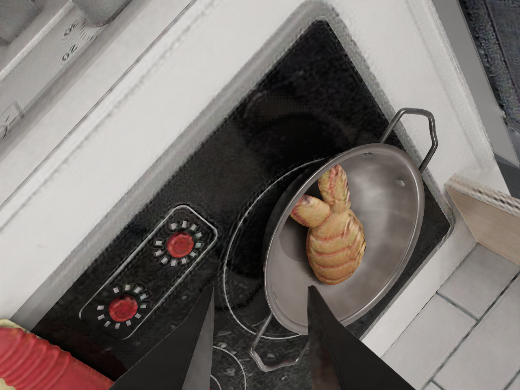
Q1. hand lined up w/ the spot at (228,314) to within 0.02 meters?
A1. no

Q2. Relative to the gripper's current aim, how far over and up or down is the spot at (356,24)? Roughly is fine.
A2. Needs 0.04 meters to the right and 0.11 meters up to point at the spot at (356,24).

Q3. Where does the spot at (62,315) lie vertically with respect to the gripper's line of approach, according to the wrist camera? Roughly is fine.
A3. 0.01 meters down.

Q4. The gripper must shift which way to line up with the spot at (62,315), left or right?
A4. Left, as far as I can tell.

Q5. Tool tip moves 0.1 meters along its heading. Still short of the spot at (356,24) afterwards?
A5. no

